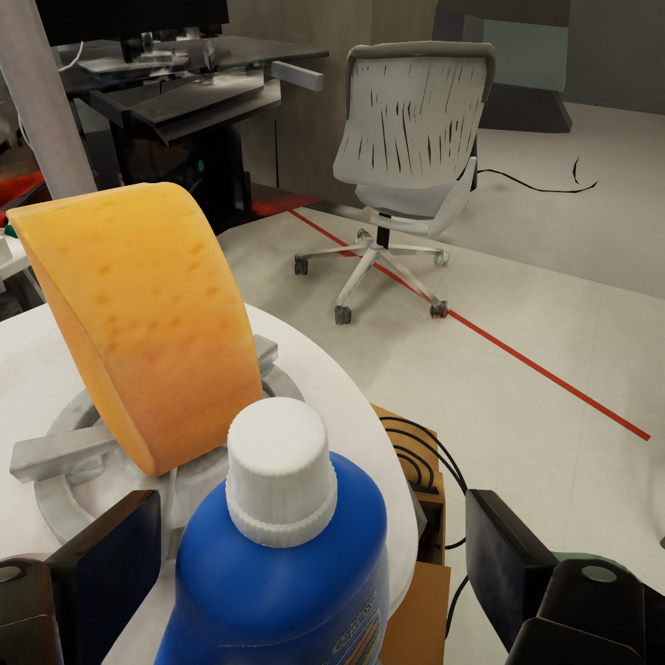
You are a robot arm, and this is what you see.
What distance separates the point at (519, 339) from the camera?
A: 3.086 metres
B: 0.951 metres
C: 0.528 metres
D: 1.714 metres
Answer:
D
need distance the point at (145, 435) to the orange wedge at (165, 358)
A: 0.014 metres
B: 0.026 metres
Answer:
B
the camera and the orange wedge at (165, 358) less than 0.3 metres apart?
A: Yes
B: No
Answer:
A
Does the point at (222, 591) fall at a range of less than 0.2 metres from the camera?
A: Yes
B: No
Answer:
A
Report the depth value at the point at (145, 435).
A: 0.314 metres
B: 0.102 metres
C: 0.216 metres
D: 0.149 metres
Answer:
D
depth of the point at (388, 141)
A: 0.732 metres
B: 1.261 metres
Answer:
B
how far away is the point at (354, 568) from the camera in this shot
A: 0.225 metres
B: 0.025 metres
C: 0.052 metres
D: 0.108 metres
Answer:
D
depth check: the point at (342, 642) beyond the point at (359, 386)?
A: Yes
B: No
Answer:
B
